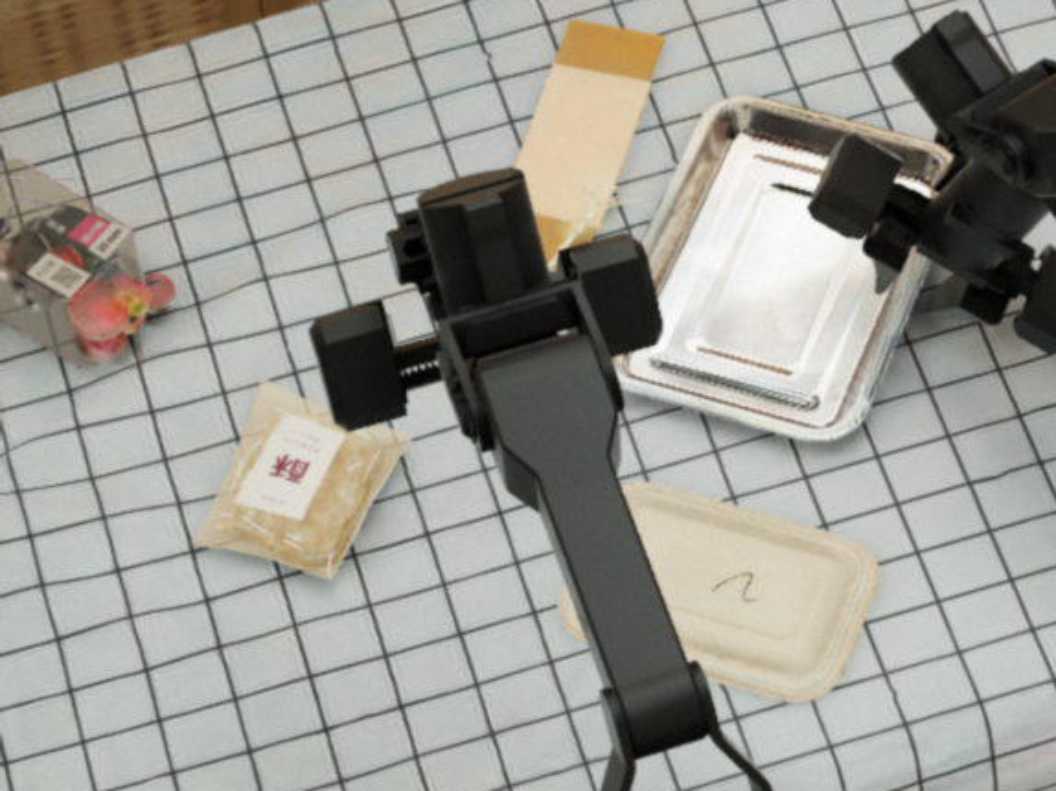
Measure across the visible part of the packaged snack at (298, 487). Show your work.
True size: about 9.4 cm
Endpoints: (233, 459), (365, 516)
Apparent size = sqrt((365 - 233)^2 + (516 - 459)^2) = 144 px
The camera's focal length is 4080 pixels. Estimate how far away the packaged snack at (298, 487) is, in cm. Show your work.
Depth = focal length * true size / apparent size = 4080 * 9.4 / 144 = 266.3 cm
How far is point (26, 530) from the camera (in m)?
2.549
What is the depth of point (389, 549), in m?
2.541
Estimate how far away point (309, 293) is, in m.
2.664
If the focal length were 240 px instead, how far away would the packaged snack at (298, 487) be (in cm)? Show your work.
Depth = focal length * true size / apparent size = 240 * 9.4 / 144 = 15.7 cm
